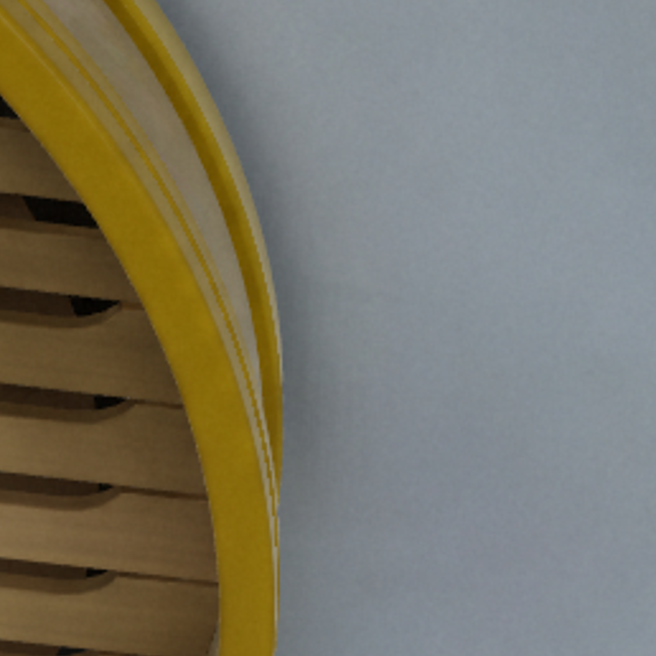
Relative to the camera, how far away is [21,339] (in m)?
0.23

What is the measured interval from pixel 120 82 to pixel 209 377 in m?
0.04

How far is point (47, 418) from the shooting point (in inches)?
9.47

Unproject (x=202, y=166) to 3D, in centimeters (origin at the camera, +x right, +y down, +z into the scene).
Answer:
(-1.6, -2.1, 23.3)

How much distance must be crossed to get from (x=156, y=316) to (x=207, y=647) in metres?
0.08

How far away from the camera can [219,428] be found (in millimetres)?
198

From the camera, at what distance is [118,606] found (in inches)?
9.90

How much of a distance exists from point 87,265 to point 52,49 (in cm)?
5.1

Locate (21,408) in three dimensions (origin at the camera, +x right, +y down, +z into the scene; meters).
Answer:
(-0.041, 0.011, 0.242)

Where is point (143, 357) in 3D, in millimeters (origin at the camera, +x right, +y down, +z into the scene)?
(-24, 4, 236)

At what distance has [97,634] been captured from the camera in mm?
253

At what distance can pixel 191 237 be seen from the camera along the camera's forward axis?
197 mm

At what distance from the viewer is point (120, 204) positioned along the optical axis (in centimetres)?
18.8

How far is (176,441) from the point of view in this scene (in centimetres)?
24.2

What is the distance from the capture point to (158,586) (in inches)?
9.85
